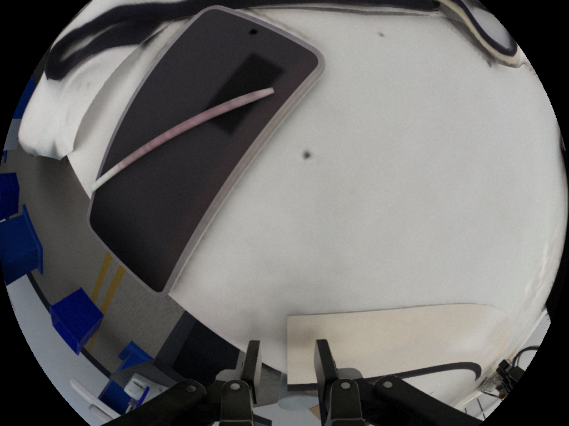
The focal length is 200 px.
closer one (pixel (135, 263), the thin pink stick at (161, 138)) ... The thin pink stick at (161, 138).
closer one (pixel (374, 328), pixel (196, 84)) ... Pixel (196, 84).
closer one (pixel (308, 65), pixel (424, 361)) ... Pixel (308, 65).
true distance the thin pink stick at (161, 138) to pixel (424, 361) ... 11.2 inches.
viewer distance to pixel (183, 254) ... 3.6 inches.
